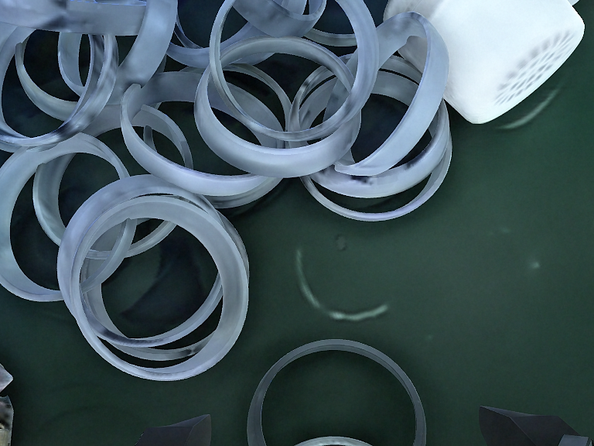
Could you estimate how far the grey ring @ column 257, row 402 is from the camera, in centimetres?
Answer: 25.9
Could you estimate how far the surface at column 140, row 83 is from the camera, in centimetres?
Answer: 28.3
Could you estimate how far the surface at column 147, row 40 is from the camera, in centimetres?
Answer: 27.5
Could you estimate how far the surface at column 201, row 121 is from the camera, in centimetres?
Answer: 27.1
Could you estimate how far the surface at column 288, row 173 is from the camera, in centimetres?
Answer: 26.6
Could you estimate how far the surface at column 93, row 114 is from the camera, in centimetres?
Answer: 27.0
